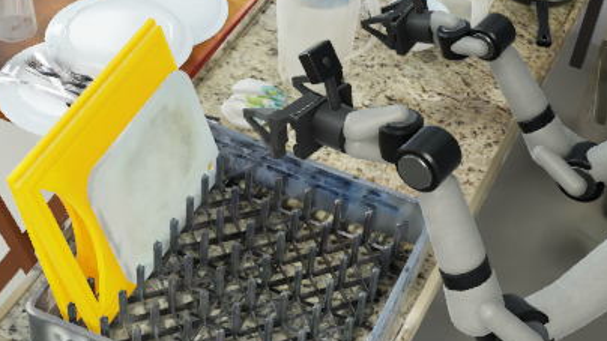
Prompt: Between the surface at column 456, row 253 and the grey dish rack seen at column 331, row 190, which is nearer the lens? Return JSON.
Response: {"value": "surface at column 456, row 253"}

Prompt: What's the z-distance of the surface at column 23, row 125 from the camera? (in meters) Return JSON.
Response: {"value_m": 2.17}

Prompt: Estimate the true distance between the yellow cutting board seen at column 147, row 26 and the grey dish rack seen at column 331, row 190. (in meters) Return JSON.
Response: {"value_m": 0.41}

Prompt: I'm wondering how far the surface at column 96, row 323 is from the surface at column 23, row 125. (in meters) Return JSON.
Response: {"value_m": 0.48}

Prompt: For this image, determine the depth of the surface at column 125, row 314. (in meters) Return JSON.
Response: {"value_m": 1.88}

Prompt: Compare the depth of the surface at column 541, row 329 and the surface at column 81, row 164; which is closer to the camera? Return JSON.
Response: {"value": "surface at column 541, row 329"}

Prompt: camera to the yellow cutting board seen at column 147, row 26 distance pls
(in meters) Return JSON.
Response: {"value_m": 1.94}

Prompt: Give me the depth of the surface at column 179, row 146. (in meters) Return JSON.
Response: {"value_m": 2.01}

